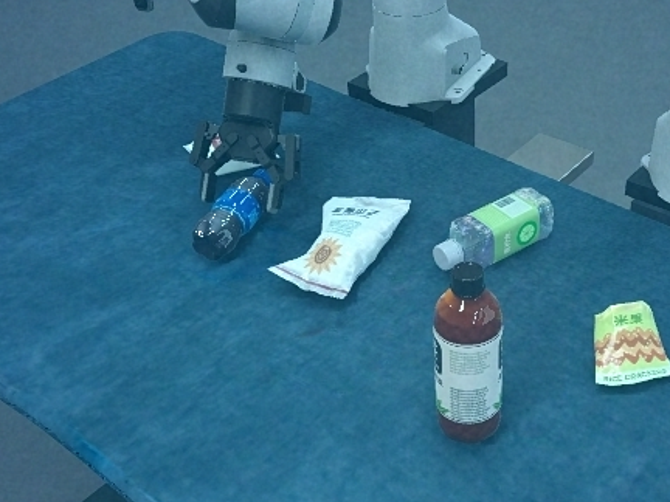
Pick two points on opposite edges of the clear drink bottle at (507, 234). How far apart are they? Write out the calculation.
True size: about 6.9 cm
Opposite edges: (492, 203), (516, 252)
Size in the image = sqrt((516 - 492)^2 + (252 - 203)^2) = 55 px
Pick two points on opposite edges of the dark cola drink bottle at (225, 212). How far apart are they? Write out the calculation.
True size: about 5.5 cm
Opposite edges: (214, 203), (247, 231)
Size in the image = sqrt((247 - 214)^2 + (231 - 203)^2) = 43 px
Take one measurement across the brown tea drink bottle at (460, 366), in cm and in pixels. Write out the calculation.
True size: about 6.6 cm
Opposite edges: (434, 366), (502, 366)
Size in the image = 502 - 434 = 68 px
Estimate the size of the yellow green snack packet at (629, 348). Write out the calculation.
True size: about 9.0 cm
Opposite edges: (620, 303), (637, 382)
Size in the image = sqrt((637 - 620)^2 + (382 - 303)^2) = 81 px
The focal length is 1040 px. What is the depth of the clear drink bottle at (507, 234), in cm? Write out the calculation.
Distance = focal length * true size / size in the image = 1040 * 6.9 / 55 = 130.5 cm
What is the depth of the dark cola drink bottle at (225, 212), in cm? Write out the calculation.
Distance = focal length * true size / size in the image = 1040 * 5.5 / 43 = 133.0 cm
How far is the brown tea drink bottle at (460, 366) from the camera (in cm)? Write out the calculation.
Distance = focal length * true size / size in the image = 1040 * 6.6 / 68 = 100.9 cm
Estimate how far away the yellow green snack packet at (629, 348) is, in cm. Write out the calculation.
Distance = focal length * true size / size in the image = 1040 * 9.0 / 81 = 115.6 cm
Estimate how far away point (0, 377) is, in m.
1.144
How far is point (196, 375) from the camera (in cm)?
114.4
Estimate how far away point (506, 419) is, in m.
1.088
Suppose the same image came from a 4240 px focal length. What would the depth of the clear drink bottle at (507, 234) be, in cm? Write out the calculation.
Distance = focal length * true size / size in the image = 4240 * 6.9 / 55 = 531.9 cm
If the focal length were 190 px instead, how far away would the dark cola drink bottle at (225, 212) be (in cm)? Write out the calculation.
Distance = focal length * true size / size in the image = 190 * 5.5 / 43 = 24.3 cm
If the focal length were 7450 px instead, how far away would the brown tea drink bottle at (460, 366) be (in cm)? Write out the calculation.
Distance = focal length * true size / size in the image = 7450 * 6.6 / 68 = 723.1 cm
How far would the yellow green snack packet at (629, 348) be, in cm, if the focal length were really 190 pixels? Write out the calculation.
Distance = focal length * true size / size in the image = 190 * 9.0 / 81 = 21.1 cm
